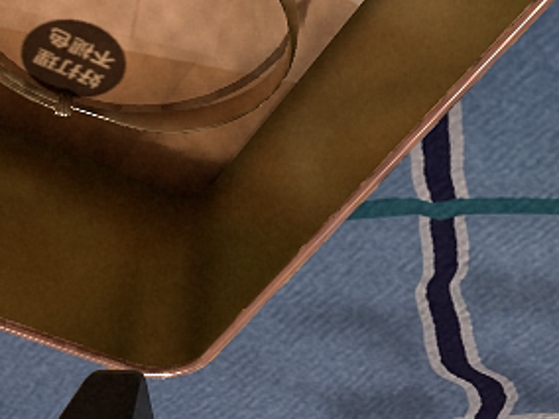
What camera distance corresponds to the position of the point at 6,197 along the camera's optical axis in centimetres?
25.6

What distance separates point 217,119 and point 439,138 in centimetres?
4.7

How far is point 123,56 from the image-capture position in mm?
251

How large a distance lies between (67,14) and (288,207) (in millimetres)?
55

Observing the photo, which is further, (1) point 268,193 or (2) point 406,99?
(1) point 268,193

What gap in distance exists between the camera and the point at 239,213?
25.7 cm

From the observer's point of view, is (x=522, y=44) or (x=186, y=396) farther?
(x=186, y=396)

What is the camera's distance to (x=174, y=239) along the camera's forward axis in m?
0.270

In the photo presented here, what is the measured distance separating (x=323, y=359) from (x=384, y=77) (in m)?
0.112

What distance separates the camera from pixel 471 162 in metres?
0.269

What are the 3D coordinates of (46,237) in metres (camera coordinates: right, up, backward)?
(-0.045, -0.005, -0.255)

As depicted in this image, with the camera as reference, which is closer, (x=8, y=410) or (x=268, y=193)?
(x=268, y=193)

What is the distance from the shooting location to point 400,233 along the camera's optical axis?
286 millimetres

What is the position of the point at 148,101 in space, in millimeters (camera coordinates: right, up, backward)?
(-26, 21, -259)

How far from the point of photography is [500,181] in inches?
10.70

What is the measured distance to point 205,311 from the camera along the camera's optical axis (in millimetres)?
252
